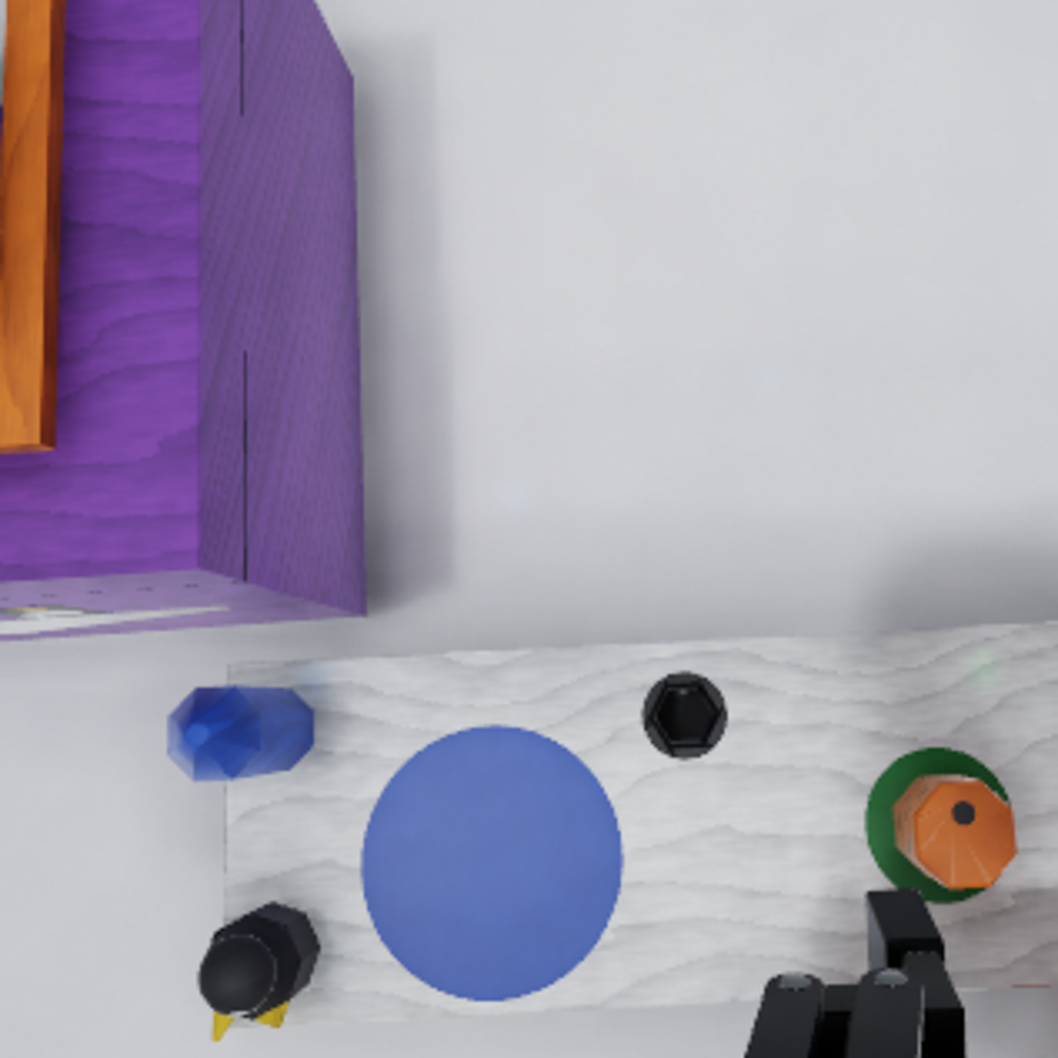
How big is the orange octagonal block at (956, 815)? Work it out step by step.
Real size ≈ 1.6 cm
Edge pixels: (956, 774), (956, 886)
Apparent size = 886 − 774 = 112 px
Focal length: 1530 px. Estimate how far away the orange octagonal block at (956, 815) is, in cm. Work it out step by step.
Depth = focal length × real size ÷ apparent size = 1530 × 1.6 ÷ 112 = 21.9 cm
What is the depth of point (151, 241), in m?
0.199
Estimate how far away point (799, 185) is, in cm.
31.7
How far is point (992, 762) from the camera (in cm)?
24.8
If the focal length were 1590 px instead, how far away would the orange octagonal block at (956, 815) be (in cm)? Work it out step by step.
Depth = focal length × real size ÷ apparent size = 1590 × 1.6 ÷ 112 = 22.7 cm
